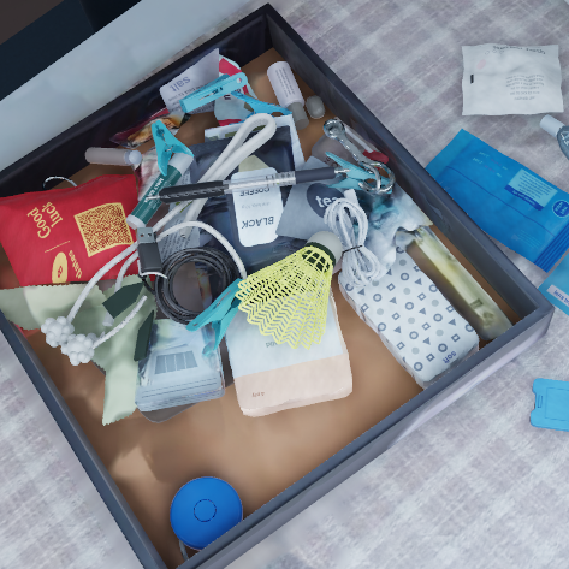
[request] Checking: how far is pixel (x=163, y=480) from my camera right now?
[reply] 26.7 inches
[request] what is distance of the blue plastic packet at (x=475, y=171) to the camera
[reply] 29.5 inches
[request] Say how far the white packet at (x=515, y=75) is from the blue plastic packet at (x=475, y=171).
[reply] 3.4 inches
